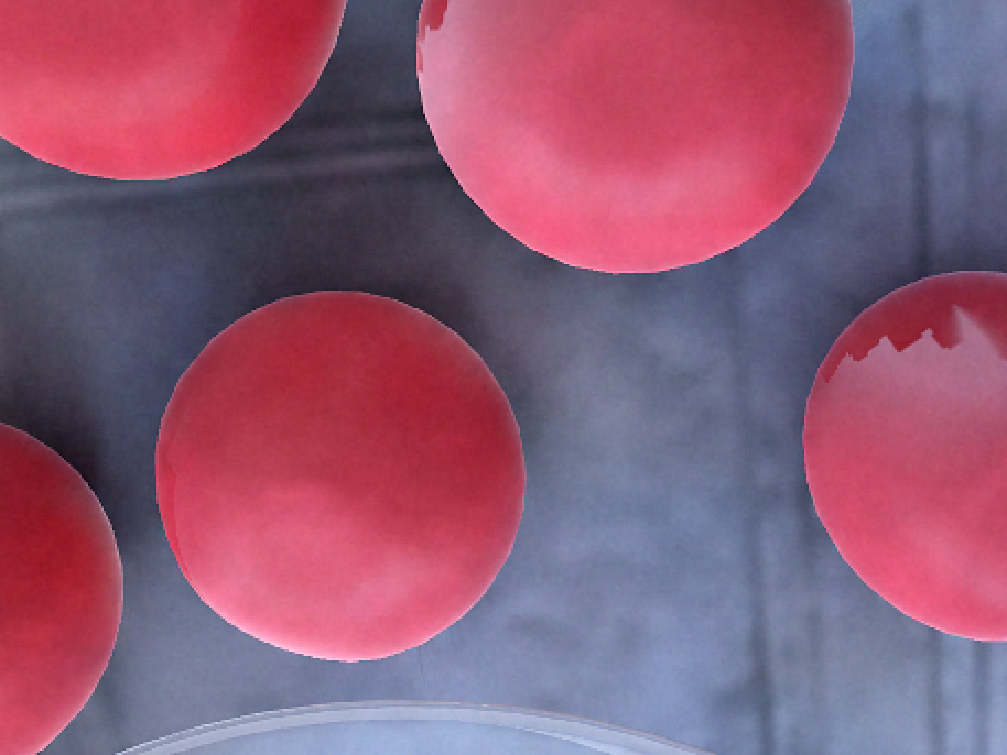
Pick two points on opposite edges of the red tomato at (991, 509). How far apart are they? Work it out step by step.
Real size ≈ 5.4 cm
Opposite edges: (991, 270), (991, 639)
Size in pixels = 639 - 270 = 369 px
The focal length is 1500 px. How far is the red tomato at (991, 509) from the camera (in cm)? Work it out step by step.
Depth = focal length * real size / size in pixels = 1500 * 5.4 / 369 = 22.0 cm
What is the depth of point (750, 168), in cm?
19.1
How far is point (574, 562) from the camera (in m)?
0.271
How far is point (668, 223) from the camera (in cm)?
19.6
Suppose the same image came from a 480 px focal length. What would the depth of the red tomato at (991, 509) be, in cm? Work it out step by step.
Depth = focal length * real size / size in pixels = 480 * 5.4 / 369 = 7.0 cm
